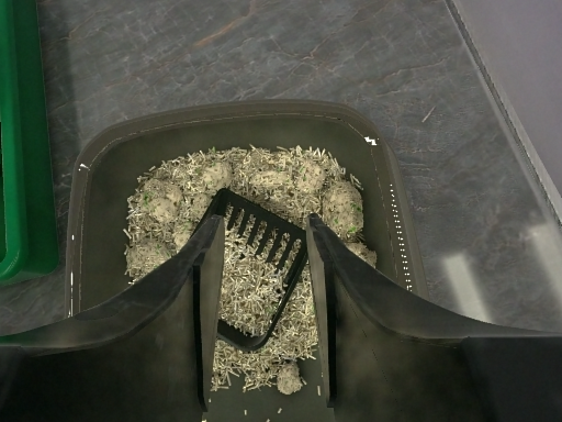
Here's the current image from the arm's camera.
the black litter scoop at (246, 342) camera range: 28cm
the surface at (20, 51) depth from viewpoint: 35cm
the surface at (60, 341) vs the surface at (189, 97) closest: The surface at (60, 341)
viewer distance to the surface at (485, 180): 33cm
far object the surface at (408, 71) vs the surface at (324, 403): The surface at (408, 71)
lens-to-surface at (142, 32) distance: 40cm
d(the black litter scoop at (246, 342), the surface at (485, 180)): 27cm
